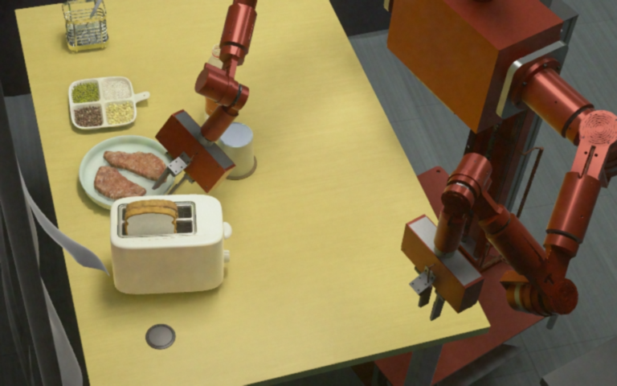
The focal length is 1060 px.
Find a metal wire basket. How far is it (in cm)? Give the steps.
Location: (96, 36)
Opposite edges: (65, 27), (106, 22)
Span in pixels = sqrt((106 - 65)^2 + (27 - 22)^2) = 41 px
Physical span ≈ 10.1 cm
Distance from the camera = focal length * physical span / span in pixels = 1060 * 10.1 / 41 = 261.1 cm
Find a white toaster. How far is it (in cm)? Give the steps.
Location: (137, 273)
Opposite edges: (111, 246), (223, 241)
Span in pixels = sqrt((223 - 111)^2 + (246 - 241)^2) = 112 px
Physical span ≈ 21.3 cm
Distance from the camera = focal length * physical span / span in pixels = 1060 * 21.3 / 112 = 201.6 cm
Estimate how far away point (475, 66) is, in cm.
205.1
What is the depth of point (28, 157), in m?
3.339
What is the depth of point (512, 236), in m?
1.718
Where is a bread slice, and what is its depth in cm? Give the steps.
Location: (149, 221)
Opposite edges: (125, 221), (175, 219)
Span in pixels = sqrt((175 - 125)^2 + (221 - 219)^2) = 50 px
Physical span ≈ 9.5 cm
Distance from the camera = focal length * physical span / span in pixels = 1060 * 9.5 / 50 = 201.4 cm
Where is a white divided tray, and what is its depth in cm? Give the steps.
Location: (78, 105)
Opposite edges: (70, 106), (149, 97)
Span in pixels = sqrt((149 - 70)^2 + (106 - 97)^2) = 80 px
Physical span ≈ 18.2 cm
Distance from the camera = focal length * physical span / span in pixels = 1060 * 18.2 / 80 = 241.2 cm
